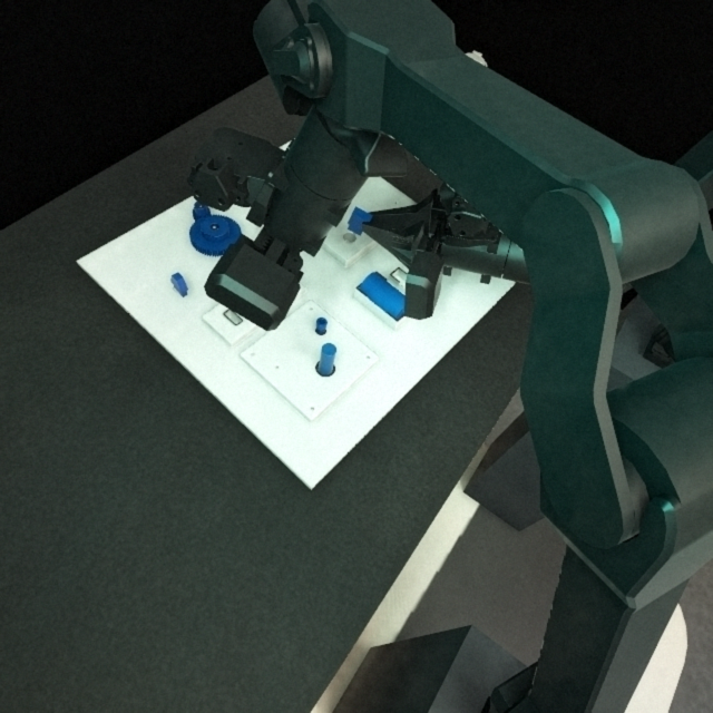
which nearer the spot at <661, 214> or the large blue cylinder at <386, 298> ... spot at <661, 214>
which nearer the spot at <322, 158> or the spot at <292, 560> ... spot at <322, 158>
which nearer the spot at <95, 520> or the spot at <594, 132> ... spot at <594, 132>
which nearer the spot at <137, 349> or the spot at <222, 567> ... spot at <222, 567>
